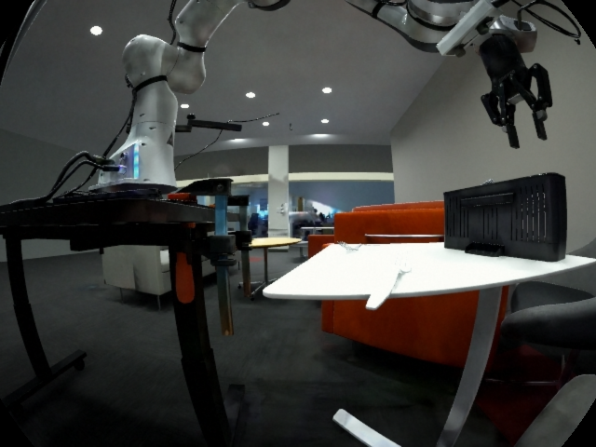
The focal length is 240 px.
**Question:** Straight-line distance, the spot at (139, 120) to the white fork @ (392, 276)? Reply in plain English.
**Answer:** Taking depth into account, the spot at (139, 120) and the white fork @ (392, 276) are 54.5 centimetres apart.

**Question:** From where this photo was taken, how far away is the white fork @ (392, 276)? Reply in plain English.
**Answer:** In camera coordinates, the white fork @ (392, 276) has a depth of 19.5 centimetres.

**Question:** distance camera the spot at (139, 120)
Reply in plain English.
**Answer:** The estimated depth of the spot at (139, 120) from the camera is 40.2 centimetres.

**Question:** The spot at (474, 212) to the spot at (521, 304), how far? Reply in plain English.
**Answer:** Measured in 3D, the distance from the spot at (474, 212) to the spot at (521, 304) is 60.9 centimetres.

